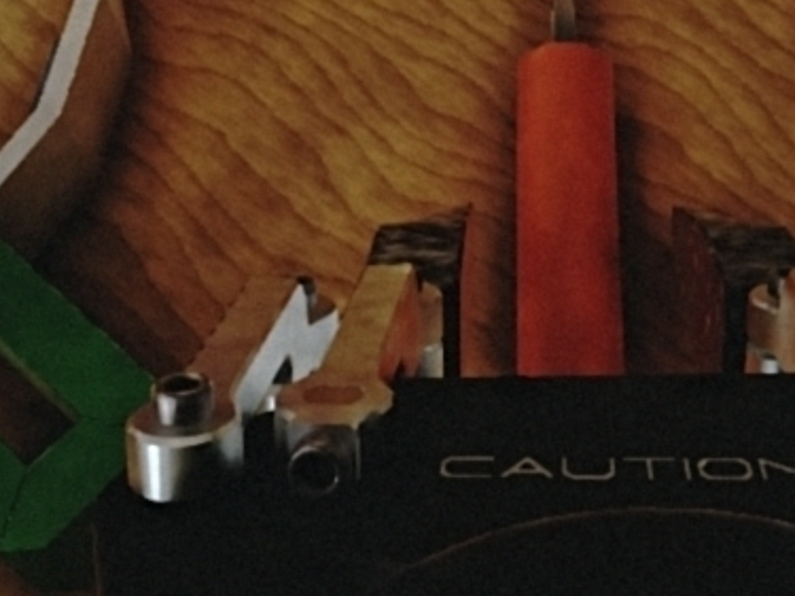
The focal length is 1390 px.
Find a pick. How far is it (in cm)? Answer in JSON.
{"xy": [575, 132], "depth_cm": 23.9}
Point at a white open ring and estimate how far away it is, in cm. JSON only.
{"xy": [32, 336], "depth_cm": 21.4}
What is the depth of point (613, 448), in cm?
12.8
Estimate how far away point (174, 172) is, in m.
0.257
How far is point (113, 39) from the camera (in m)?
0.258
